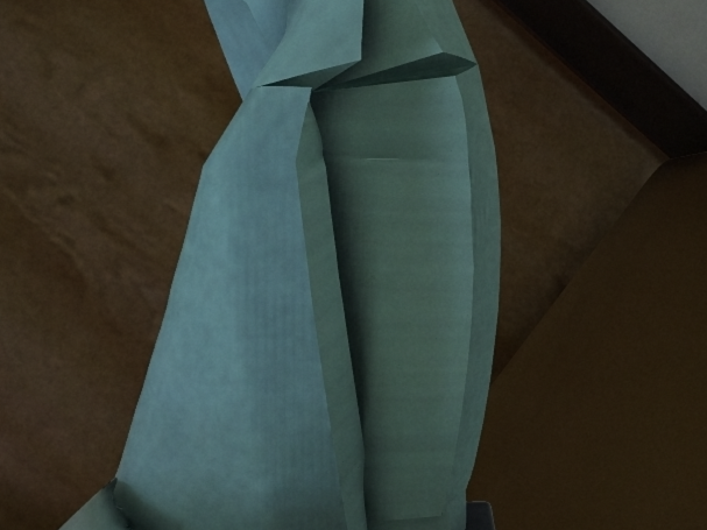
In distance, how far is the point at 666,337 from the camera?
83.0 centimetres

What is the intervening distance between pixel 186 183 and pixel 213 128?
0.043 metres

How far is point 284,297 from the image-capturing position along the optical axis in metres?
0.147

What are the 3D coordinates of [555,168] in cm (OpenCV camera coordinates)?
(14.8, -7.1, 113.1)

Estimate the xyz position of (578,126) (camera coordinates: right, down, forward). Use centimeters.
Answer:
(16.6, -10.2, 113.6)

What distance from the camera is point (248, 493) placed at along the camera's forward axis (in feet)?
0.495

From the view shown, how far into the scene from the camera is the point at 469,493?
3.003 feet

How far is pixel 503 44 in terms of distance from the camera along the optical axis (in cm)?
112.3

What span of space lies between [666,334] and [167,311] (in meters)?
0.705

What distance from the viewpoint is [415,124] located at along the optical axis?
0.163 metres

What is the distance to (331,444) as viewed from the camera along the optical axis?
0.493 feet

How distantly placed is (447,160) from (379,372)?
2.4 centimetres

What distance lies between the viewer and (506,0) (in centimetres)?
111.4

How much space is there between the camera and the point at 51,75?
3.432 feet

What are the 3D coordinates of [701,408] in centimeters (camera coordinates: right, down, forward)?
(16.6, 6.8, 73.6)
